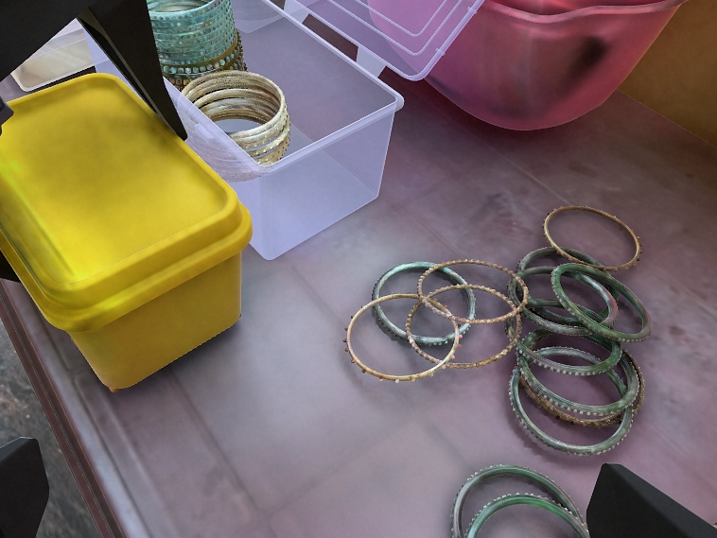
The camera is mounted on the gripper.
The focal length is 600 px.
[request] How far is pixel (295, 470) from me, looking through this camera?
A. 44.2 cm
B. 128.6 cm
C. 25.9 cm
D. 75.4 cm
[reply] C
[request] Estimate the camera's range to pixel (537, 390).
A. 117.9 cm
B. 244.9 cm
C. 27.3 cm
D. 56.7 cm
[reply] C
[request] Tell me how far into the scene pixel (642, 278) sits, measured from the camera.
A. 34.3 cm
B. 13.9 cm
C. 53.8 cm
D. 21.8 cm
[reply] A
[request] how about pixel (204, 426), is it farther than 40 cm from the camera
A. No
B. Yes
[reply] A
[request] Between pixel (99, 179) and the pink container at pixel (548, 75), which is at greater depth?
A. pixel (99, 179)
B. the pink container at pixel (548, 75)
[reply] B
